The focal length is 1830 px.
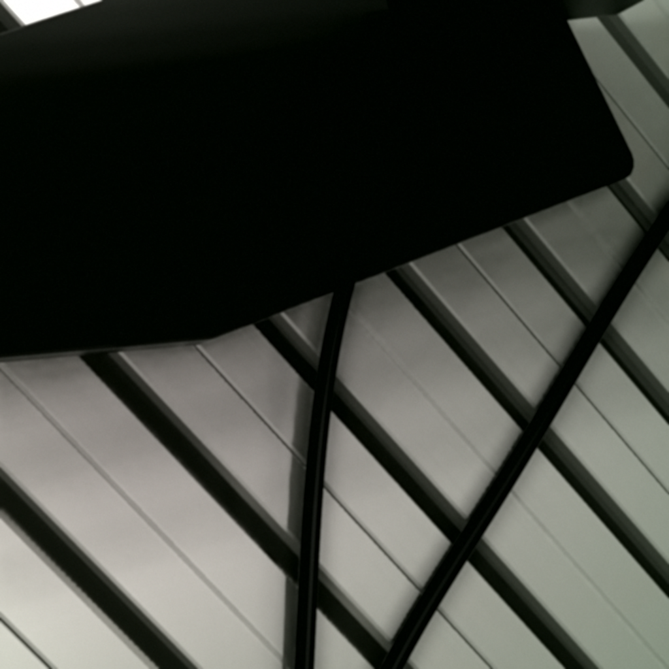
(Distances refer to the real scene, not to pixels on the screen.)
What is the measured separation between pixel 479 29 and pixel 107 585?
0.195 m

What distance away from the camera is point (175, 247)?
46.5cm

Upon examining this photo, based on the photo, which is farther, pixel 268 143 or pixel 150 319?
pixel 268 143

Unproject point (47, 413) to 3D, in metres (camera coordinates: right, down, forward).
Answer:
(-0.070, 0.019, 0.442)

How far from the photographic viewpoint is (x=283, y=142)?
1.616 ft

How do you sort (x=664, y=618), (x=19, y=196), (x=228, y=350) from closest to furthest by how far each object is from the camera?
1. (x=19, y=196)
2. (x=228, y=350)
3. (x=664, y=618)

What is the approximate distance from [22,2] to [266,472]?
13.6cm

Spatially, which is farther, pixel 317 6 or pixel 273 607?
pixel 317 6

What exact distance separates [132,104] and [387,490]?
12.4 cm

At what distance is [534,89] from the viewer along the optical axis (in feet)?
1.813

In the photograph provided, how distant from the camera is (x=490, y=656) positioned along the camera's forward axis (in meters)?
0.502

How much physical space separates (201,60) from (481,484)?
0.465 ft

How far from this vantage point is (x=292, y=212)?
48.9 cm

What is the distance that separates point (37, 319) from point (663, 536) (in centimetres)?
21.5

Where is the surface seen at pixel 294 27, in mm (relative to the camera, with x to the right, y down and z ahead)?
(-11, -85, 504)

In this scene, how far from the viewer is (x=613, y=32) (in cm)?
60.7

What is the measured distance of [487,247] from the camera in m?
0.537

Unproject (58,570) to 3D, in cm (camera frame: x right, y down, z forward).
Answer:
(-6.8, 5.8, 44.8)

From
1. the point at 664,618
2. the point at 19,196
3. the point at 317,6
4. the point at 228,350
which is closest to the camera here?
the point at 19,196

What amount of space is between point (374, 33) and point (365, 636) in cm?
17.0

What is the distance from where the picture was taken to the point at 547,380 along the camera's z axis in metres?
0.539

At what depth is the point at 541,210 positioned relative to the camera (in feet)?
1.783

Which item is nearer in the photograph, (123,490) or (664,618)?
(123,490)
